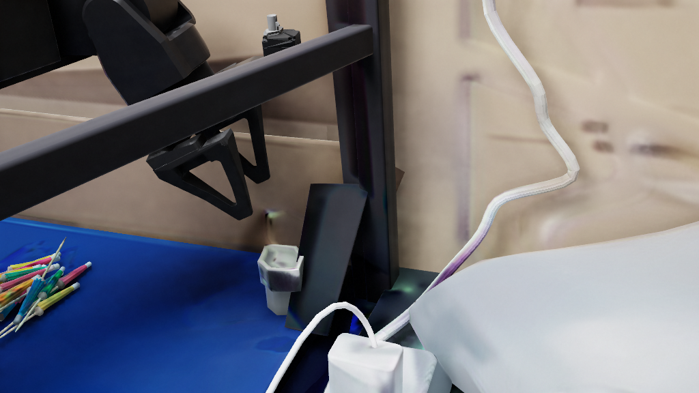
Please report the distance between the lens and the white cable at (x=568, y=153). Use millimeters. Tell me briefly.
Relative to the camera, the white cable at (x=568, y=153) sits at a depth of 530 millimeters.
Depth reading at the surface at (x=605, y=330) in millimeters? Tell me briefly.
Looking through the camera, the surface at (x=605, y=330) is about 456 millimeters away.
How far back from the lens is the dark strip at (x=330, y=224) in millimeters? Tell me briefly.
From the viewpoint of this photo, the dark strip at (x=330, y=224) is 592 millimeters away.
